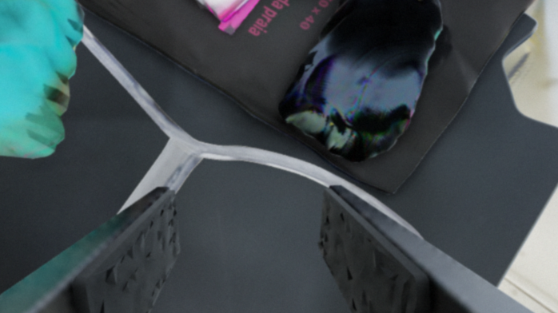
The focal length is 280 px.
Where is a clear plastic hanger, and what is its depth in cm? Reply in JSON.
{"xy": [177, 166], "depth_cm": 27.7}
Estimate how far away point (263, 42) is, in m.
0.30
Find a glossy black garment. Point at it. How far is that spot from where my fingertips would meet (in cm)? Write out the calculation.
Where the fingertips would meet: pixel (249, 221), depth ~ 9.2 cm
Glossy black garment: pixel (356, 122), depth ~ 25.8 cm
Forward = object depth - fingertip depth = 25.8 - 9.2 = 16.6 cm
Right of the fingertips ~ 9.9 cm
Down from the fingertips ~ -7.6 cm
Distance = sqrt(forward**2 + right**2 + down**2) = sqrt(16.6**2 + 9.9**2 + (-7.6)**2) = 20.8 cm
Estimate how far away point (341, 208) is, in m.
0.07
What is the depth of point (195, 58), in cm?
29.4
